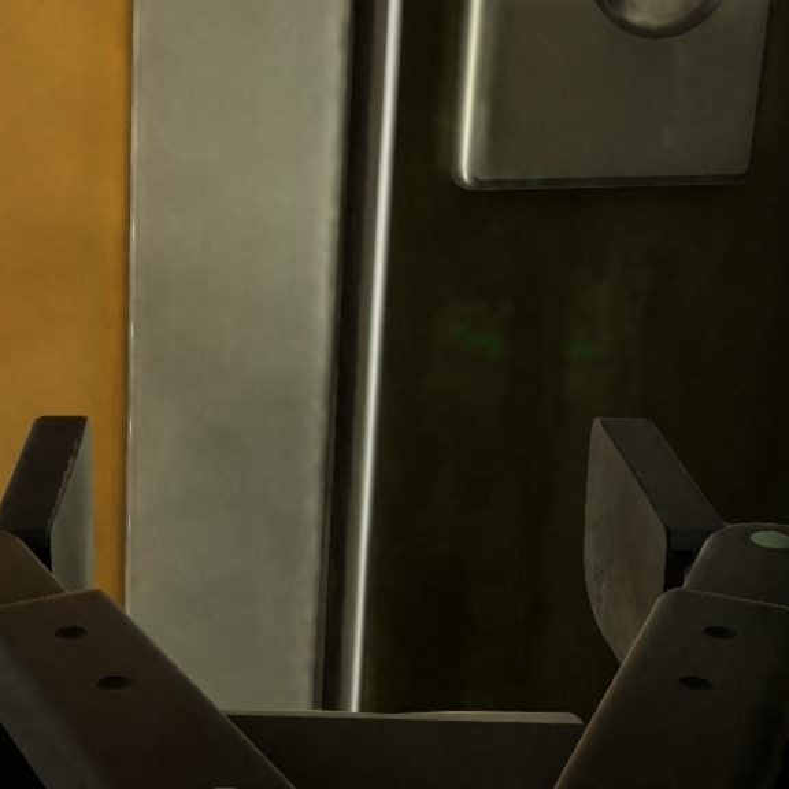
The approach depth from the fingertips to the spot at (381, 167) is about 2.8 inches.
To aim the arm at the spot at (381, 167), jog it 0.4 inches right and 1.1 inches up.
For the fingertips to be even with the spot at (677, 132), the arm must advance 3.1 inches.
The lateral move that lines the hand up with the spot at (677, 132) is 2.3 inches right.
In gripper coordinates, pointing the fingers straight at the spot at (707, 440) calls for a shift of 2.8 inches right and 1.0 inches down.
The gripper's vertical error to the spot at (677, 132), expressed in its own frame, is 1.2 inches up.
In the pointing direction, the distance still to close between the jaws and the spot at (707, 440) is 3.5 inches.
